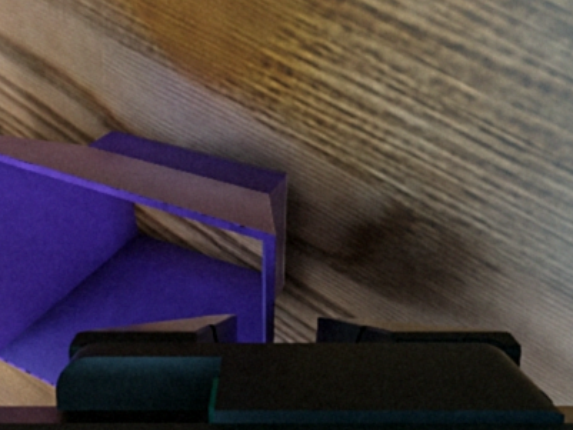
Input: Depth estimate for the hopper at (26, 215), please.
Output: About 20.4 centimetres
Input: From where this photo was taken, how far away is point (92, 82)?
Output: About 21.5 centimetres
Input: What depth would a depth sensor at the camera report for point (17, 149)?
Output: About 16.1 centimetres
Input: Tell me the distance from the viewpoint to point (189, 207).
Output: About 12.7 centimetres
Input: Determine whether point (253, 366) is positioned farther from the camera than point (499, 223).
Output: No
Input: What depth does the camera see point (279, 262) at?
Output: About 21.2 centimetres
